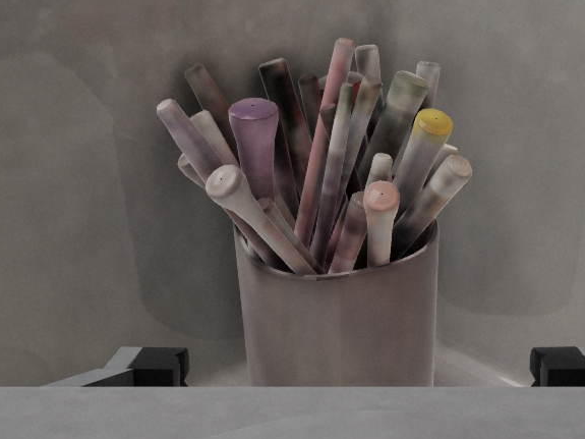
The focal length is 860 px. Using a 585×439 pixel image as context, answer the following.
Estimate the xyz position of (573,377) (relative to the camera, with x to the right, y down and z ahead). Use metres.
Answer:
(0.058, 0.032, 0.175)

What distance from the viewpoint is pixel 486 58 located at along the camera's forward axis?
0.999 ft

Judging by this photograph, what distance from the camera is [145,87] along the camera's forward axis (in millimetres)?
298

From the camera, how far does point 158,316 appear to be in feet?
1.128

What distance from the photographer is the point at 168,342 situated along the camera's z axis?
13.87 inches

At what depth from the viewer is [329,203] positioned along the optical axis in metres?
0.278

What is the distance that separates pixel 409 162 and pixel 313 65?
0.074 m

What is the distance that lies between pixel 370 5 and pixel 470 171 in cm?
9.8

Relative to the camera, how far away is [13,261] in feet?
0.985

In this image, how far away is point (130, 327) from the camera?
13.35 inches

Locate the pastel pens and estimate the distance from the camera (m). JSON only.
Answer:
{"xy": [172, 118], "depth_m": 0.243}

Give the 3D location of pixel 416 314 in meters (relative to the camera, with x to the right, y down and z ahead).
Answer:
(0.041, 0.032, 0.287)

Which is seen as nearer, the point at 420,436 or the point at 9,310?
the point at 420,436

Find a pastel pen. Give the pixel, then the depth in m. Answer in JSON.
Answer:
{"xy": [230, 190], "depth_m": 0.231}

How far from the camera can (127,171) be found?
30.9 cm

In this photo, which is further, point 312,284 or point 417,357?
point 417,357

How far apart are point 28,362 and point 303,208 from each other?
114 millimetres

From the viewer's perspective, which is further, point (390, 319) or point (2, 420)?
point (390, 319)

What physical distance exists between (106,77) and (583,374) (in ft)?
0.606
